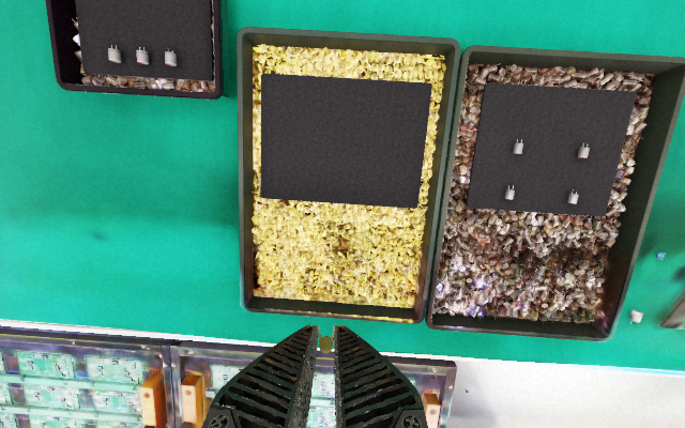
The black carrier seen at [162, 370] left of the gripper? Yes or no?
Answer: yes
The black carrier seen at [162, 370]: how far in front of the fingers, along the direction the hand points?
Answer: 150 millimetres
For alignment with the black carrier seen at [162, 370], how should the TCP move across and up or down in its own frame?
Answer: left 207 millimetres and down 188 millimetres
